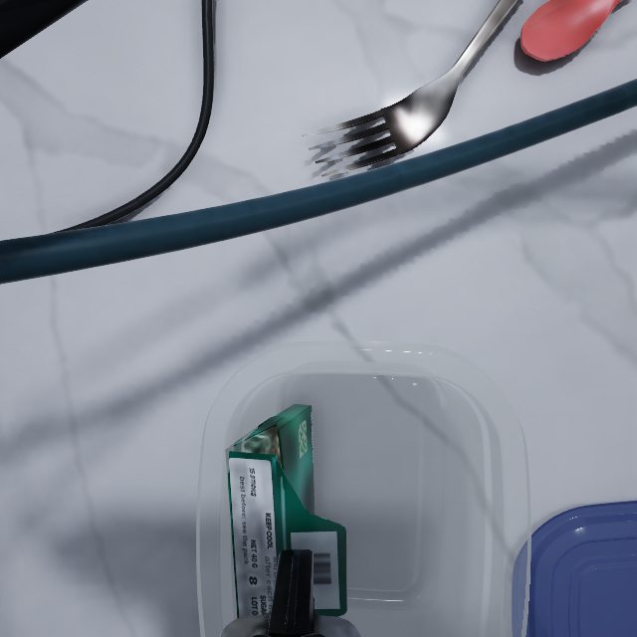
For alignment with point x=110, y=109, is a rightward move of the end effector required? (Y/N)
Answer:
N.
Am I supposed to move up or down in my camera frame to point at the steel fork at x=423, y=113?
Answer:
Up.
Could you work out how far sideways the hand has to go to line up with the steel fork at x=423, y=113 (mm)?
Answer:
55 mm right.
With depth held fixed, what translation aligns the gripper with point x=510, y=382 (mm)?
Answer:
97 mm right, 48 mm up.
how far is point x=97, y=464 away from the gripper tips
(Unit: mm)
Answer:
Approx. 141 mm.
